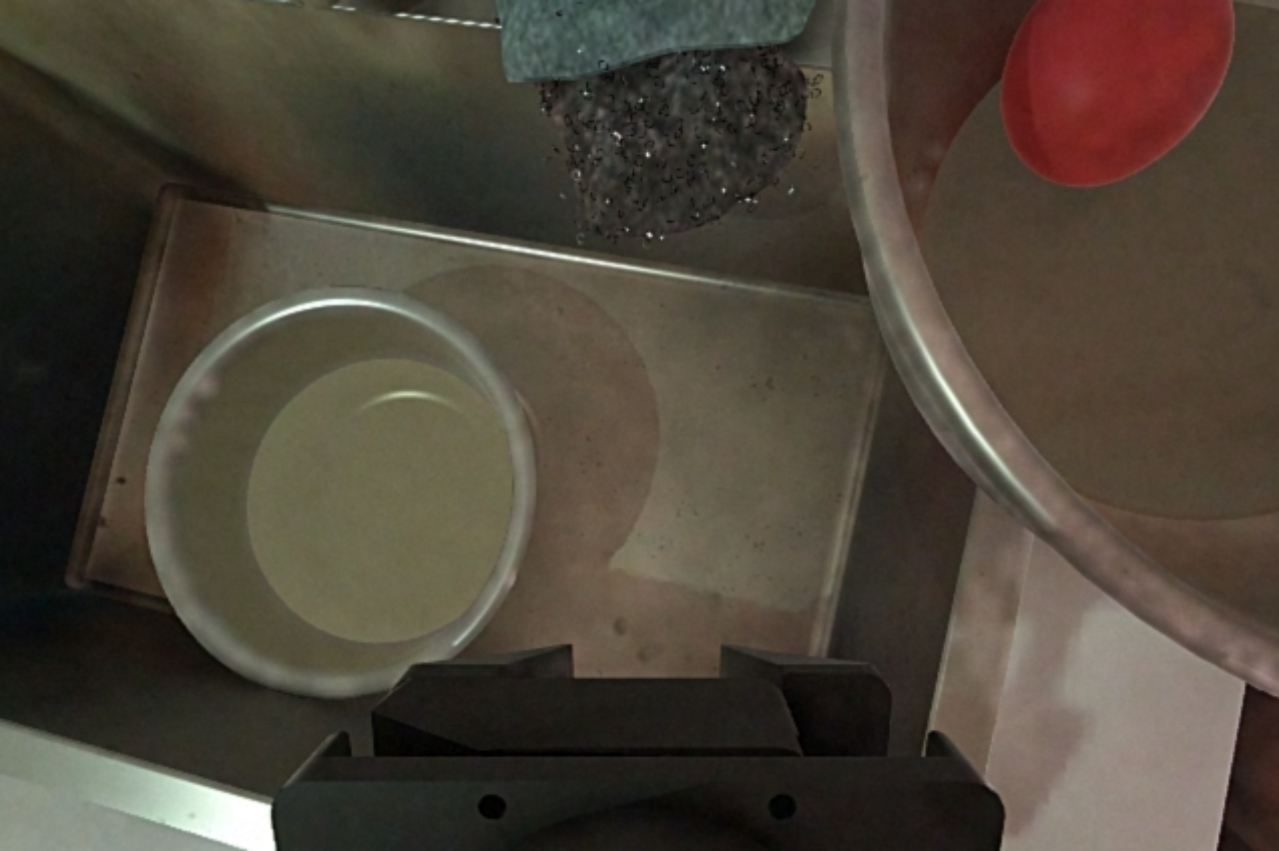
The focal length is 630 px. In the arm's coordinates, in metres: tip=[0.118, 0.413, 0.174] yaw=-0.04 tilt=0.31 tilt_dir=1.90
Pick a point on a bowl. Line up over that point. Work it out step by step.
Bowl: at (354, 484)
Going straight down, the gripper lands at: (692, 601)
Error right in the image ≈ -0.238 m
Error up in the image ≈ 0.084 m
Image right, in the arm's axes = (cos(yaw), sin(yaw)) = (cos(-0.04), sin(-0.04)) = (0.999, -0.040)
Image up, in the arm's axes = (-sin(yaw), cos(yaw)) = (0.040, 0.999)
Move = error right × image right + error up × image up = -0.238 × (0.999, -0.040) + 0.084 × (0.040, 0.999) = (-0.234, 0.093) m
Target = tip + move = (0.118, 0.413) + (-0.234, 0.093) = (-0.116, 0.506) m
Length of the move = √((-0.234)² + 0.093²) = 0.252 m
Already lined up (within 0.02 m)? 0.252 ≥ 0.02, so no
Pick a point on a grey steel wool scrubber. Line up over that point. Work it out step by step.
Grey steel wool scrubber: at (715, 107)
Going straight down, the gripper lands at: (692, 601)
Error right in the image ≈ 0.021 m
Error up in the image ≈ 0.216 m
Image right, in the arm's axes = (cos(yaw), sin(yaw)) = (cos(-0.04), sin(-0.04)) = (0.999, -0.040)
Image up, in the arm's axes = (-sin(yaw), cos(yaw)) = (0.040, 0.999)
Move = error right × image right + error up × image up = 0.021 × (0.999, -0.040) + 0.216 × (0.040, 0.999) = (0.030, 0.215) m
Target = tip + move = (0.118, 0.413) + (0.030, 0.215) = (0.148, 0.628) m
Length of the move = √(0.030² + 0.215²) = 0.217 m
Already lined up (within 0.02 m)? 0.217 ≥ 0.02, so no
